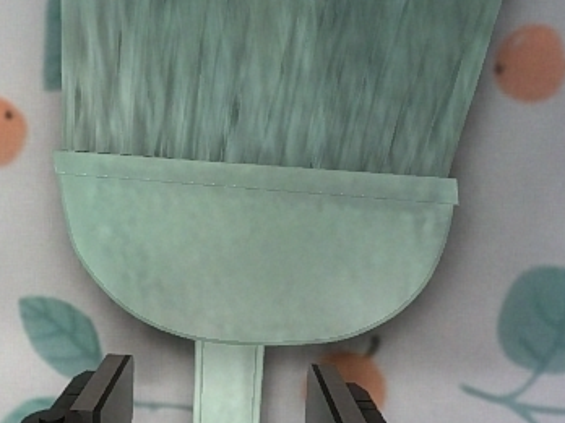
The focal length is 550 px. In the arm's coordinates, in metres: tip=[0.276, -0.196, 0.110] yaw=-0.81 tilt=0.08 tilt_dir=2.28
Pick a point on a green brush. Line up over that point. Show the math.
Green brush: pixel (367, 62)
Where the gripper would land: (223, 383)
Offset right in the image: about 0.034 m
Offset up in the image: about 0.092 m
Image right, in the arm's axes = (cos(yaw), sin(yaw)) = (cos(-0.81), sin(-0.81)) = (0.689, -0.724)
Image up, in the arm's axes = (-sin(yaw), cos(yaw)) = (0.724, 0.689)
Move = offset right * image right + offset up * image up = 0.034 * (0.689, -0.724) + 0.092 * (0.724, 0.689) = (0.090, 0.039) m
Target = tip + move = (0.276, -0.196) + (0.090, 0.039) = (0.366, -0.157) m
Distance to move = sqrt(0.090^2 + 0.039^2) = 0.098 m
Lined up before moving (within 0.02 m)? 0.098 >= 0.02, so no
